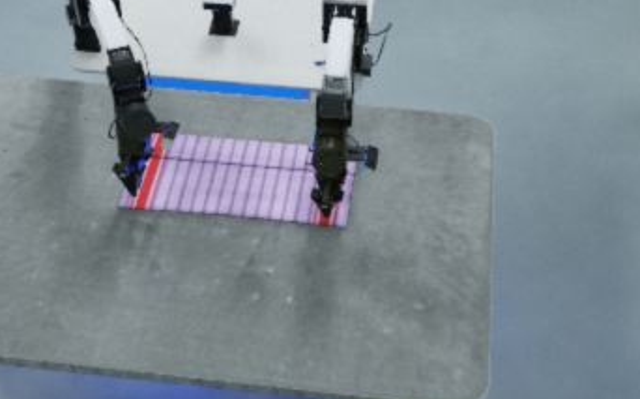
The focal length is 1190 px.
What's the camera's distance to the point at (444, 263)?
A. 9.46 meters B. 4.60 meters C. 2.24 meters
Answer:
C. 2.24 meters
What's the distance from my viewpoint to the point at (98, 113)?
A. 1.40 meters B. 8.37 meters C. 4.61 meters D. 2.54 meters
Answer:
D. 2.54 meters
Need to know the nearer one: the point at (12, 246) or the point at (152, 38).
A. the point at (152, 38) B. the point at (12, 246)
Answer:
B. the point at (12, 246)
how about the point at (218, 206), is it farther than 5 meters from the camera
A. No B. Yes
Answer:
A. No
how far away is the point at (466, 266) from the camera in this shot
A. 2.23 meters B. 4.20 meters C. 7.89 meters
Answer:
A. 2.23 meters
